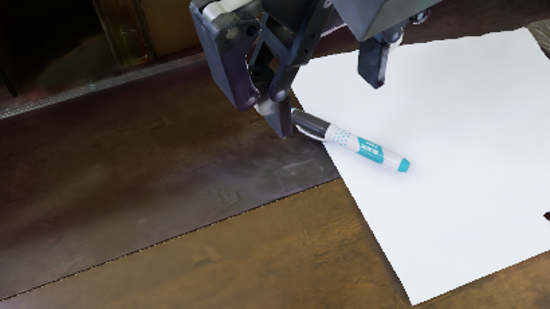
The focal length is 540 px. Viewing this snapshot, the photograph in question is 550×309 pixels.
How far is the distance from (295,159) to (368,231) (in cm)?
10.5

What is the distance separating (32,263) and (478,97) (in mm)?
466

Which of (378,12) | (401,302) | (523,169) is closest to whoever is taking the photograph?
(378,12)

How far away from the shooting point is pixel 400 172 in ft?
1.689

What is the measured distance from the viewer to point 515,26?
639 millimetres

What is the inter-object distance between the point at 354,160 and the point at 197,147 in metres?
0.161

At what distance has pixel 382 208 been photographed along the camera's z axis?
0.492 metres

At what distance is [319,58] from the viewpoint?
624 mm

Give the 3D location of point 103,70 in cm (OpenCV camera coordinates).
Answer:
(-20.0, -9.8, 63.1)

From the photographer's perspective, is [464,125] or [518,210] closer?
[518,210]

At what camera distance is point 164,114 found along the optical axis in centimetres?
58.7

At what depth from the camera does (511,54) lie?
0.603 m

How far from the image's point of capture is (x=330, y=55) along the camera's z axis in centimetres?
62.6

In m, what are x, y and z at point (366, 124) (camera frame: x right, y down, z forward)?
(0.096, -0.032, 0.556)

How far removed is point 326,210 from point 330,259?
0.049 meters

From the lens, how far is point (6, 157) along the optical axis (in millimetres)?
565
